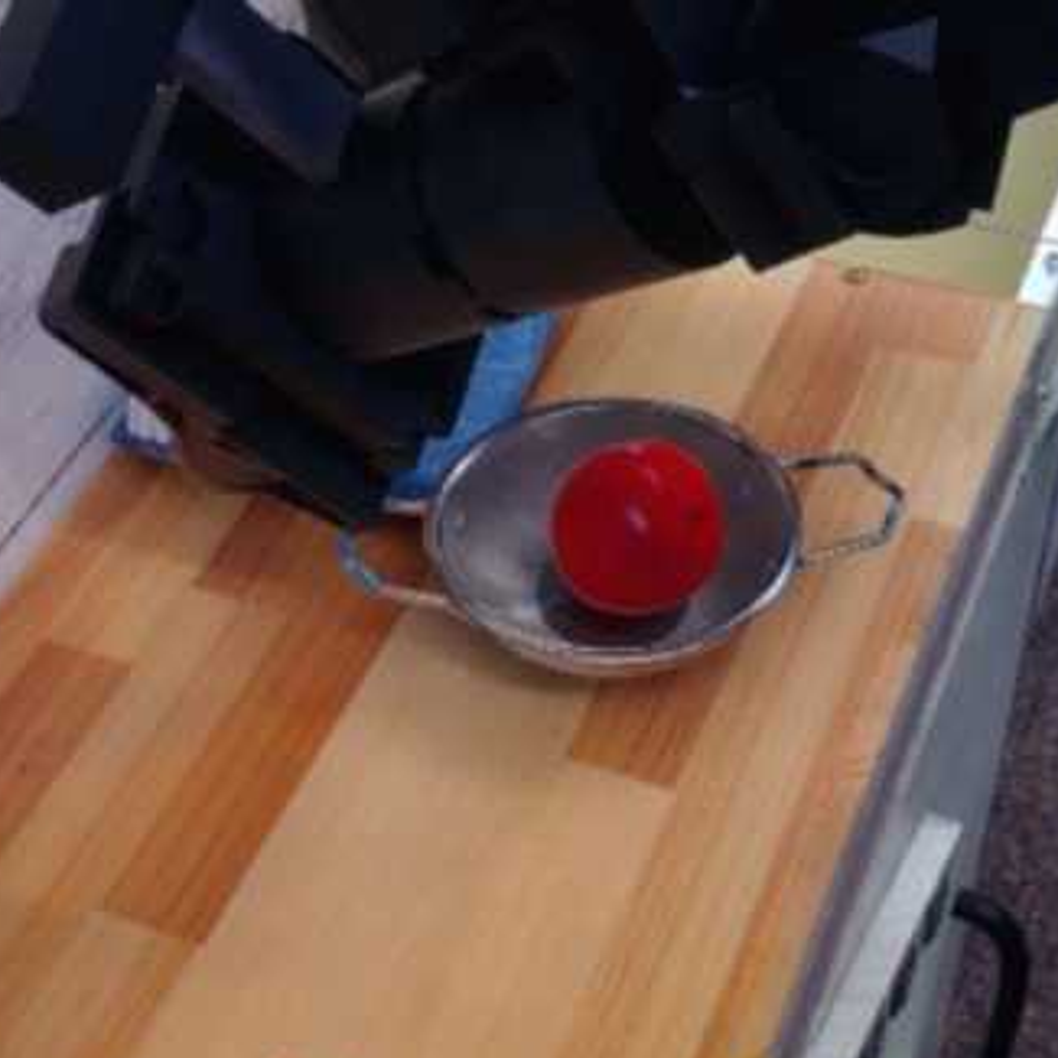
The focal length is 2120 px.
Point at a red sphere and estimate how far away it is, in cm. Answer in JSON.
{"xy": [662, 538], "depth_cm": 53.5}
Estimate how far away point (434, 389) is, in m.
0.519
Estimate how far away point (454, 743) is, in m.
0.542
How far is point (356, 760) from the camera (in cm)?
54.0
